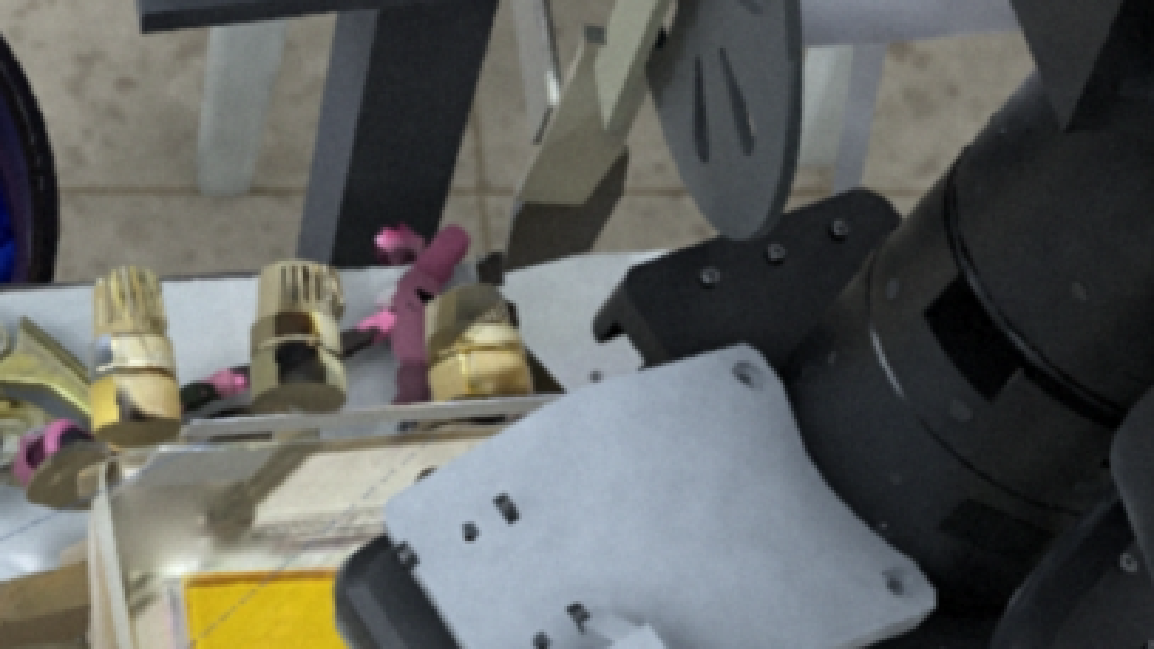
<question>Is the sewing machine tension knob @ (123, 350) more than 7.6 millimetres in width?
A) Yes
B) No</question>
<answer>A</answer>
<question>Please report the distance between the lens and the metal bracket @ (577, 185).
A) 586 millimetres
B) 227 millimetres
C) 141 millimetres
D) 365 millimetres</question>
<answer>A</answer>
<question>If you measured the sewing machine tension knob @ (123, 350) with a tape, what would you get along its longest side?
A) 56 millimetres
B) 25 millimetres
C) 37 millimetres
D) 84 millimetres</question>
<answer>C</answer>
<question>How far is the metal bracket @ (577, 185) from the sewing machine tension knob @ (123, 350)?
A) 24 millimetres
B) 12 millimetres
C) 103 millimetres
D) 50 millimetres</question>
<answer>C</answer>
